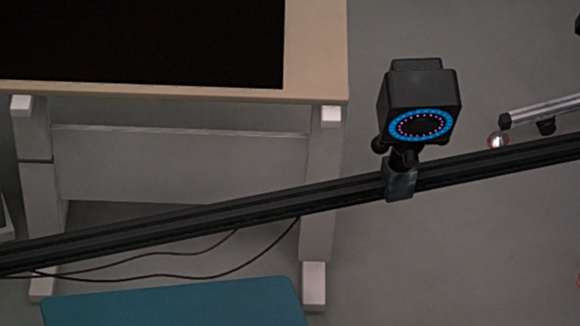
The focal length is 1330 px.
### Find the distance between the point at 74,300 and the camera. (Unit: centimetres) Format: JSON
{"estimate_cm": 329}

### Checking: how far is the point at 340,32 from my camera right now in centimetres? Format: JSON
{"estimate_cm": 320}

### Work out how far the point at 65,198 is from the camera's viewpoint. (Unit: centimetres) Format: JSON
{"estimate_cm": 337}

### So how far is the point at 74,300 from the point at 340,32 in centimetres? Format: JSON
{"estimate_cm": 93}

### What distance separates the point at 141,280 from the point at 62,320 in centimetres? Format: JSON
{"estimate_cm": 33}

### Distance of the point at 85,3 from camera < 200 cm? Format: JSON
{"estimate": false}

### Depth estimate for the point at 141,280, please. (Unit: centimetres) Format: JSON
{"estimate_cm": 353}

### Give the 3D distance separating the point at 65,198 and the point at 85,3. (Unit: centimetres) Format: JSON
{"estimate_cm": 51}

